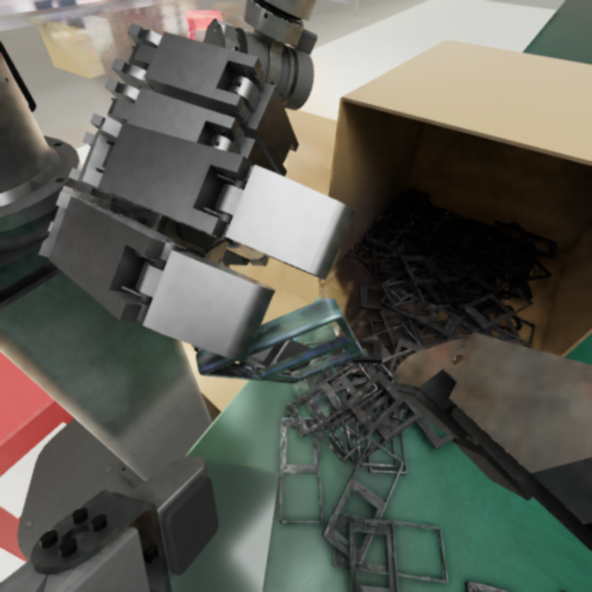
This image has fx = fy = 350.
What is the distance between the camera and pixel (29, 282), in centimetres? 25.8 centimetres
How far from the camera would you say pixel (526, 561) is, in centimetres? 39.7 centimetres
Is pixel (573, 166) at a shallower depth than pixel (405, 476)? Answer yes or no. no
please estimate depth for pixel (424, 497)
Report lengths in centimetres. 43.7 centimetres
